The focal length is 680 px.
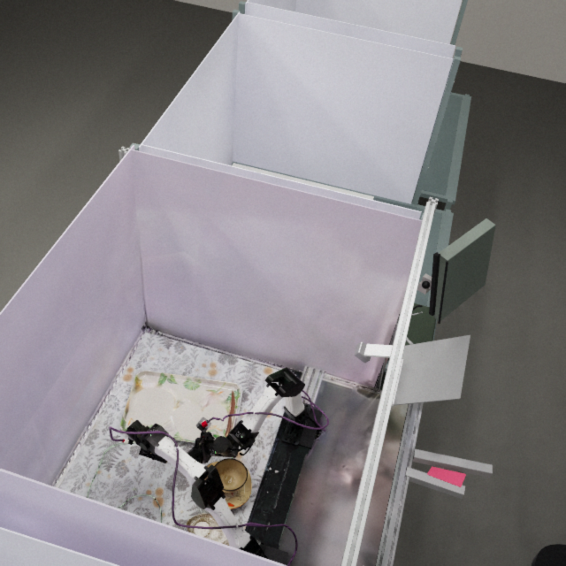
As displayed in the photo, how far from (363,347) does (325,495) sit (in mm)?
973

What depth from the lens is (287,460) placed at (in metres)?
2.665

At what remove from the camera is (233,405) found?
2.801 meters

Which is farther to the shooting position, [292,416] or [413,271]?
[292,416]

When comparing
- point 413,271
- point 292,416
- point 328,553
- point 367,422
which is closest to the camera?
point 413,271

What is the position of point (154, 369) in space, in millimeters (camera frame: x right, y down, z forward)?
(-548, 367, 2903)

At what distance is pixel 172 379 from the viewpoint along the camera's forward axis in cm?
286.4

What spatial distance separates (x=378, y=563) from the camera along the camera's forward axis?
242.5cm

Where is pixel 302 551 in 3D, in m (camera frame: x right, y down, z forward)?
(0.068, 0.956, 2.428)

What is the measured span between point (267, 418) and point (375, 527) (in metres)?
0.598

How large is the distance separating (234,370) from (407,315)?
1.217 m

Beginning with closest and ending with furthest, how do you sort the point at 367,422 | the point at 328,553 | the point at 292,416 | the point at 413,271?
the point at 413,271 → the point at 328,553 → the point at 292,416 → the point at 367,422

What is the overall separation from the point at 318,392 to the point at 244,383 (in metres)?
0.318

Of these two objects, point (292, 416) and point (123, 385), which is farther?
point (123, 385)

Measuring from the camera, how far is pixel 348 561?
4.622 feet

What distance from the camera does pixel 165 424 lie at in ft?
8.921

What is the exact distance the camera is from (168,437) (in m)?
2.222

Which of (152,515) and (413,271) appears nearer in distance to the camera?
(413,271)

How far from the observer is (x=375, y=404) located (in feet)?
9.454

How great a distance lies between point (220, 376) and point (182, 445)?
1.181ft

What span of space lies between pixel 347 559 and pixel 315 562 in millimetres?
1087

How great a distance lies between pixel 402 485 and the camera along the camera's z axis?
2640 mm

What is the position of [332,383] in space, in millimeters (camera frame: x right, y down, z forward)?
(212, 433, 2938)
